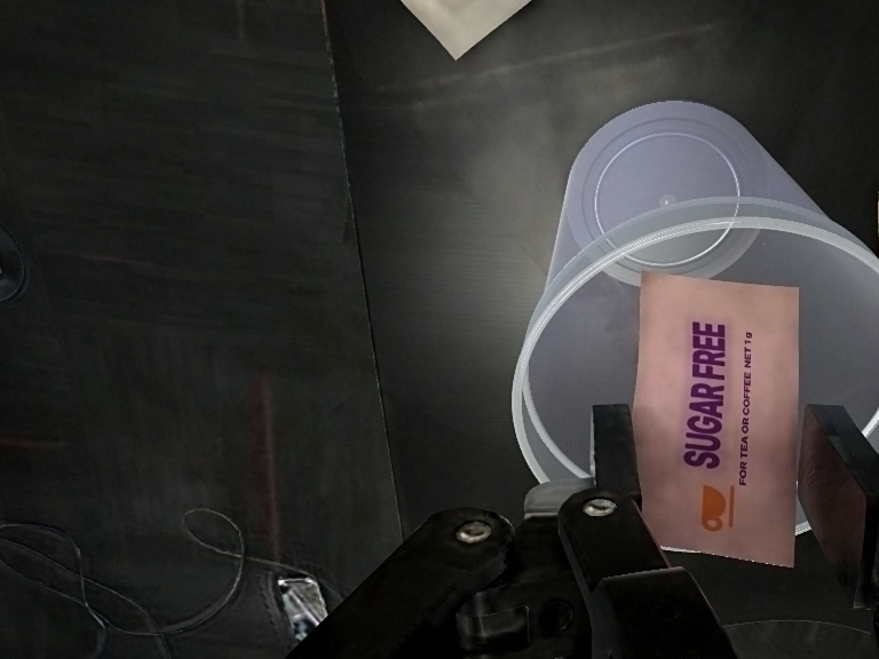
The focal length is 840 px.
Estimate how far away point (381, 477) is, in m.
1.686
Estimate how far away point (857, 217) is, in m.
0.284
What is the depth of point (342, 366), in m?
1.538
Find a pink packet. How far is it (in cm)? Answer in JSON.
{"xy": [717, 378], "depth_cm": 18.0}
